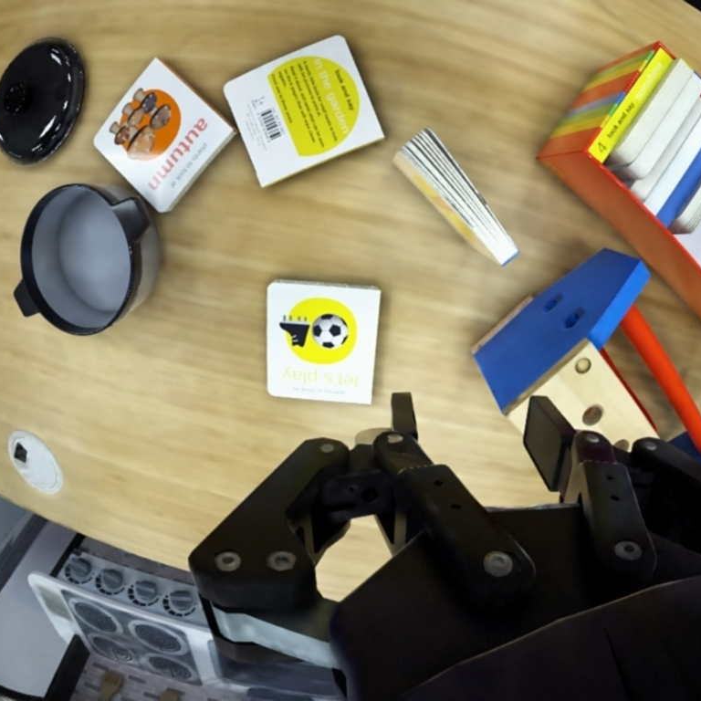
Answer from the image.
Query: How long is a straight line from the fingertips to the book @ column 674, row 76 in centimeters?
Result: 25.0
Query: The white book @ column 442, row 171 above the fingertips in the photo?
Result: yes
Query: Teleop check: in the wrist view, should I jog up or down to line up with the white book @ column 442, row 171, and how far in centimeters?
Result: 10.2 up
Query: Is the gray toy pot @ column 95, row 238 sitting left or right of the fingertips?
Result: left
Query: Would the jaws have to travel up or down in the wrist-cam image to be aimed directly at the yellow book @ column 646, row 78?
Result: up
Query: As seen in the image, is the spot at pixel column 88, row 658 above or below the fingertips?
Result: below
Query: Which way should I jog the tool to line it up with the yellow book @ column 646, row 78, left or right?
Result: right
